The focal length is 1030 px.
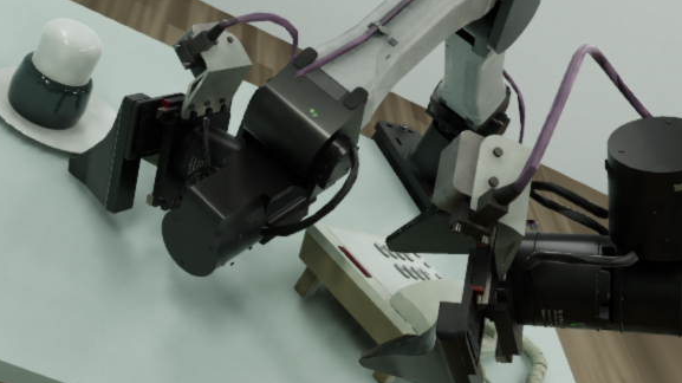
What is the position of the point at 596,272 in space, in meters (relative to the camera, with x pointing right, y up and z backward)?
(0.145, -0.046, -0.590)

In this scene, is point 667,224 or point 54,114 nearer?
point 667,224

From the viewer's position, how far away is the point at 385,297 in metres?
0.860

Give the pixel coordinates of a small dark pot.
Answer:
(63,108)

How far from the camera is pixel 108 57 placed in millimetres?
1113

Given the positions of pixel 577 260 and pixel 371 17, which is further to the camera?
pixel 371 17

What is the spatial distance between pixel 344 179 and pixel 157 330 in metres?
0.425

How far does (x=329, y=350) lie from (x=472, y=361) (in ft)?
1.034

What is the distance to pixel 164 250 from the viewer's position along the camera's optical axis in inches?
34.60

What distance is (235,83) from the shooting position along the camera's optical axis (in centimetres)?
86.5

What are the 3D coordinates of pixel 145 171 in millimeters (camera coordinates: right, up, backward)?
(-184, 18, -964)

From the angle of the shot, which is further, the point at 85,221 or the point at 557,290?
the point at 85,221

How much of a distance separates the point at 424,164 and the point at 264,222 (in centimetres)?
46.1

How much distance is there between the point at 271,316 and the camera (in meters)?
0.881

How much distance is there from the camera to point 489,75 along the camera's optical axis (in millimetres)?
1053

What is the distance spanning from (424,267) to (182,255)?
332mm

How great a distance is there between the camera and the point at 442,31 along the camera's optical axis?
83.7cm

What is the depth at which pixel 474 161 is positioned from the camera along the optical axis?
563mm
